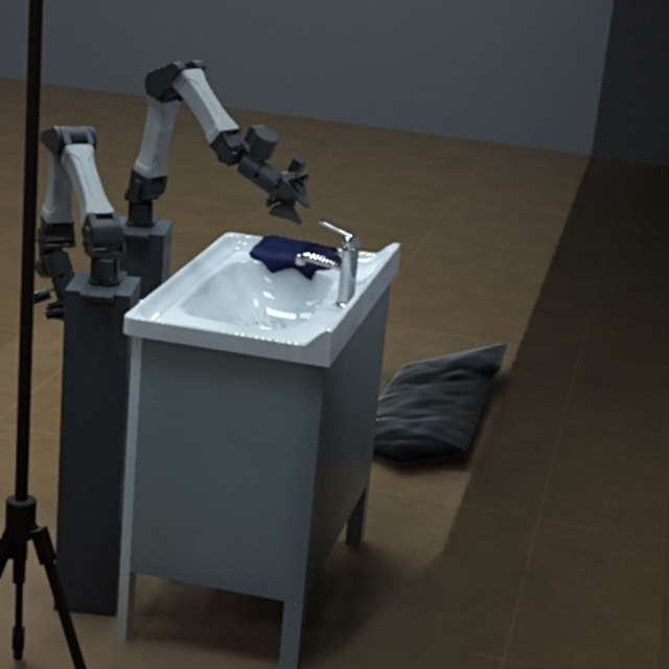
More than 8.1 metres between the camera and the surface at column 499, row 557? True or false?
False.

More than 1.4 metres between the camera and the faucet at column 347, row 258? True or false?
True.

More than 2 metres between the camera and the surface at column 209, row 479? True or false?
True.

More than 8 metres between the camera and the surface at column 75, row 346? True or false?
False.

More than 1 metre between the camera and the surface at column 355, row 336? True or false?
True.

